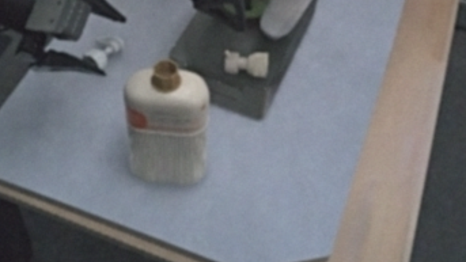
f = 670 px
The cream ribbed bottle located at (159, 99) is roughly 97 mm across.
